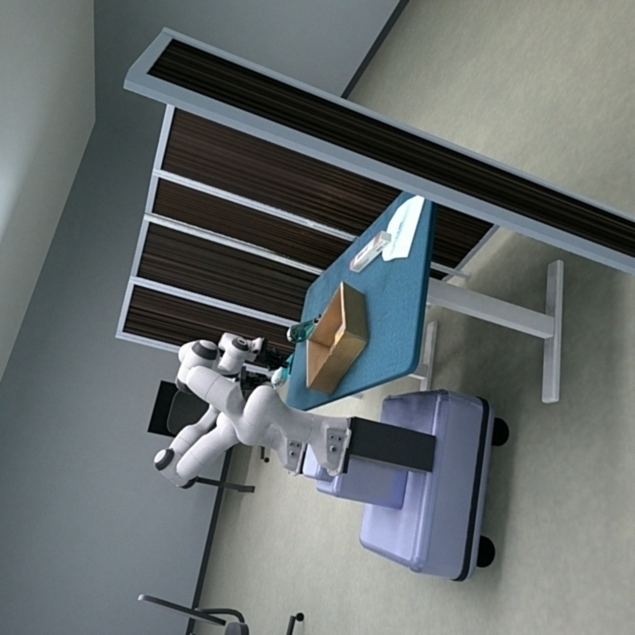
Between the green spray bottle seen at 294,336 and the flat white bag seen at 400,243, the lens is nearest to the flat white bag.
The distance from the camera to point 515,314 comes out to 2.26 m.
Of point 359,201 and the cardboard box seen at 345,308, the more distant from the viewpoint is point 359,201.
From the lens, point 461,233 is about 2.89 m away.
